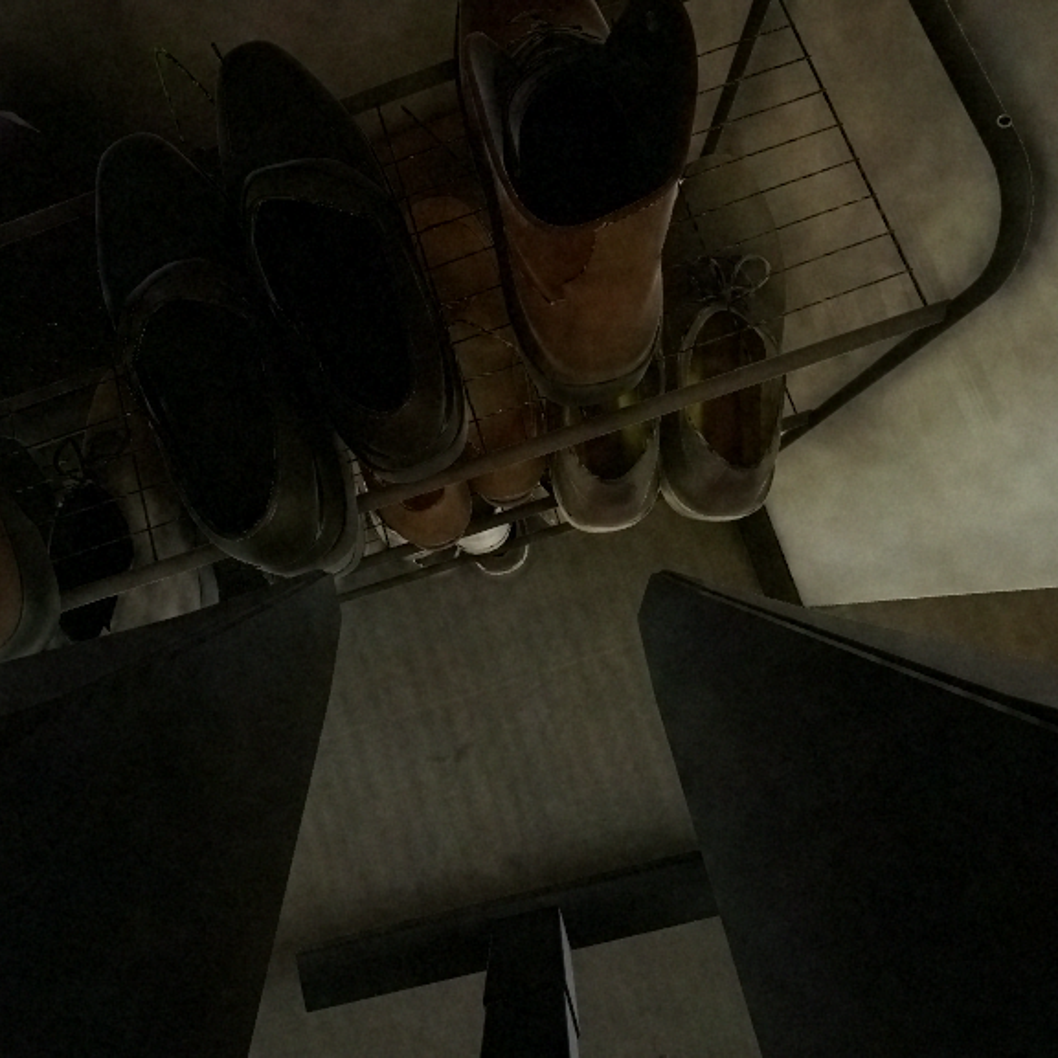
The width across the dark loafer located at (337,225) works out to 94 millimetres.
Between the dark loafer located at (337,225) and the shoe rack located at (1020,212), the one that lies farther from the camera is the dark loafer.
